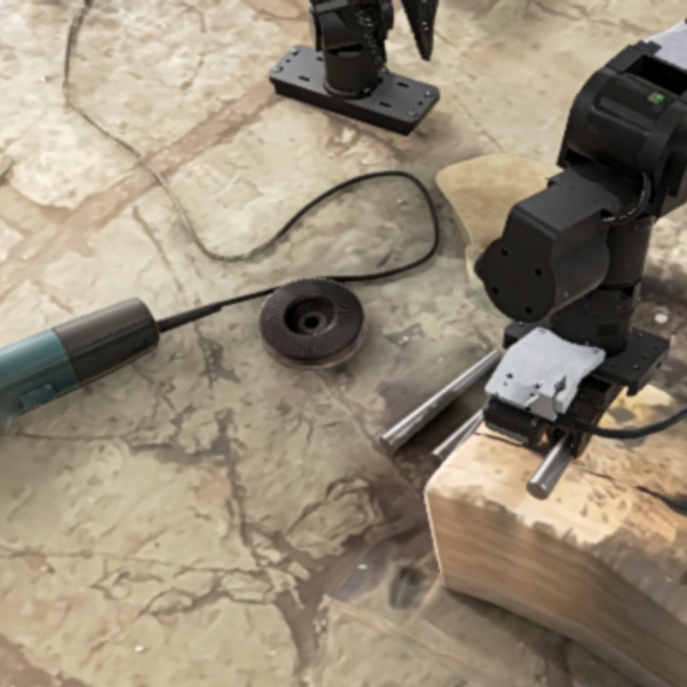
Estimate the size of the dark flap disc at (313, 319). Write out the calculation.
Actual size ≈ 10.6 cm
Edges: (257, 319), (363, 319)
Size in the image = 363 - 257 = 106 px
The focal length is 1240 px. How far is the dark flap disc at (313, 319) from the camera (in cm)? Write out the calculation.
Distance = focal length · actual size / size in the image = 1240 · 10.6 / 106 = 124.0 cm
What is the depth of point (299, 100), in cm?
146.9
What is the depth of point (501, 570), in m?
0.990
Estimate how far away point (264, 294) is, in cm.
125.6
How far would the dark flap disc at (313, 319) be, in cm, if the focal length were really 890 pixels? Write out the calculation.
Distance = focal length · actual size / size in the image = 890 · 10.6 / 106 = 89.0 cm
